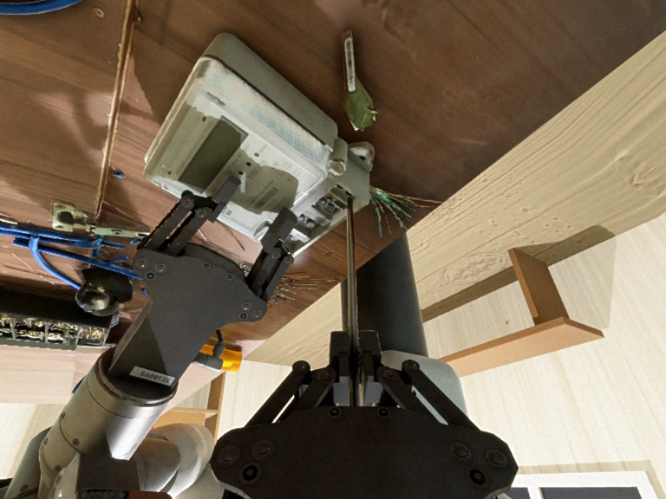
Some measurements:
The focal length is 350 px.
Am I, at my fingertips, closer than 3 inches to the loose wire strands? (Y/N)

N

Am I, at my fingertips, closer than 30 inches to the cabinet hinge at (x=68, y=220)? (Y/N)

Y

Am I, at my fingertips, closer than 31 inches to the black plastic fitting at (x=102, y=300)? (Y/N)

Y

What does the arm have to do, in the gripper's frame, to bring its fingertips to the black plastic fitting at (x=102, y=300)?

11.1 inches to the left, 4.6 inches down, 7.9 inches forward

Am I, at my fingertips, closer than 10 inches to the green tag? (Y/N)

Y

